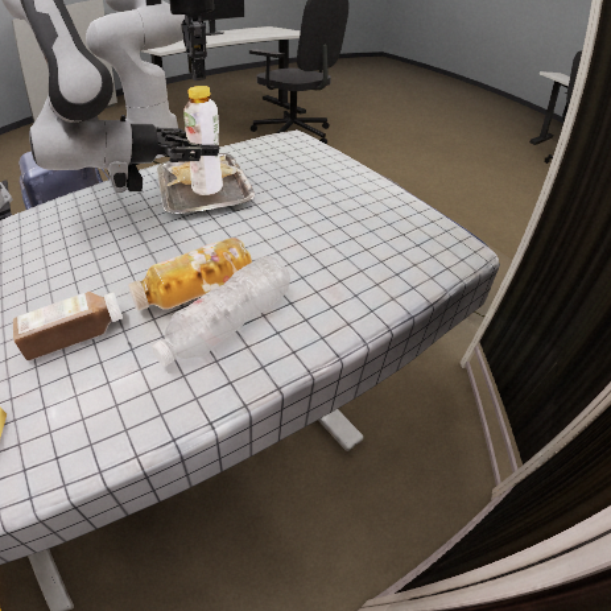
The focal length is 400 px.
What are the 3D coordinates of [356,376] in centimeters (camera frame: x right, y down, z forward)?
(7.6, 10.4, 57.7)

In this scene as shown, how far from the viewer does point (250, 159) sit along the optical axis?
3.074 ft

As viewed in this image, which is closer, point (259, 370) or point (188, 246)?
point (259, 370)

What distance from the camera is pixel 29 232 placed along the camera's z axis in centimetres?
68.5

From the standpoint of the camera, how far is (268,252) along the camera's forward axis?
0.68 meters

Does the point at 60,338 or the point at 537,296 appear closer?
the point at 60,338

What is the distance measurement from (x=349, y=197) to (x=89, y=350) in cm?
59.2

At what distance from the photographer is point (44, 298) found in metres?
0.56

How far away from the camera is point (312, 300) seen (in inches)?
23.72

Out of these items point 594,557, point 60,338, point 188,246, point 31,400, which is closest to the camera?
point 594,557

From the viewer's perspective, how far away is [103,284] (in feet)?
1.95

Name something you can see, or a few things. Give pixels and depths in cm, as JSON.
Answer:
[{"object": "brown drink bottle", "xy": [53, 330], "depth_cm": 46.1}, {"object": "clear water bottle", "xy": [219, 323], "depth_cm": 49.0}]

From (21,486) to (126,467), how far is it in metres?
0.14

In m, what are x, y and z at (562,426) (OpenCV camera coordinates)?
(0.640, 0.303, 0.822)

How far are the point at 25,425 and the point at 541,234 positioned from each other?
119.2 cm

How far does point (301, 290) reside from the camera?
2.018 ft

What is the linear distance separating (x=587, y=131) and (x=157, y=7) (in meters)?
1.05

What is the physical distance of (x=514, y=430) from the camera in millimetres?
1045
